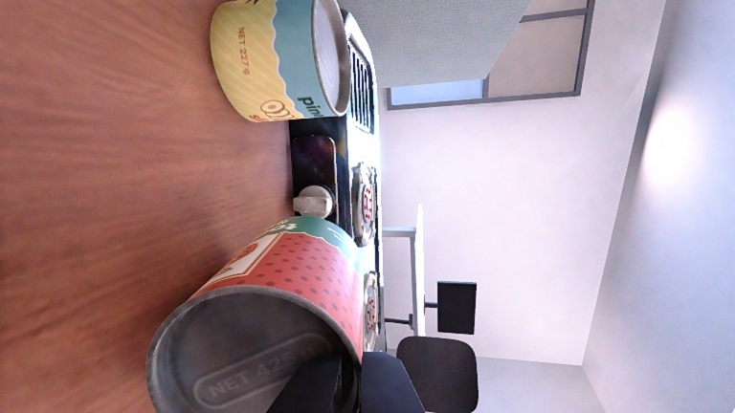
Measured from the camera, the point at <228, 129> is 16.7 cm away.
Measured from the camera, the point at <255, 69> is 15.2 cm away.
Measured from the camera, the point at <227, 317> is 9.5 cm away.
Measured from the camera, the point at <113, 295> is 10.7 cm away.
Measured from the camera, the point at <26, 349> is 8.4 cm away.
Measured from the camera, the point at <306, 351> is 9.8 cm away.
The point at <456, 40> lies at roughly 35.9 cm from the camera.
